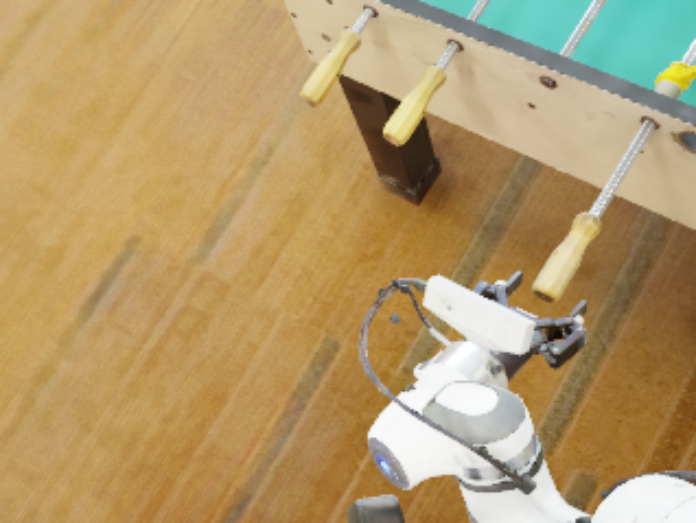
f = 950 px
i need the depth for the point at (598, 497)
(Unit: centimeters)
191
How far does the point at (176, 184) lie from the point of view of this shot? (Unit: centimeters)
240
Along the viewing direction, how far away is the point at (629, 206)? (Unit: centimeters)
213
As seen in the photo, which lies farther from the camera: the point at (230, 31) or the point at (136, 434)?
point at (230, 31)
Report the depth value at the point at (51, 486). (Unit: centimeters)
216
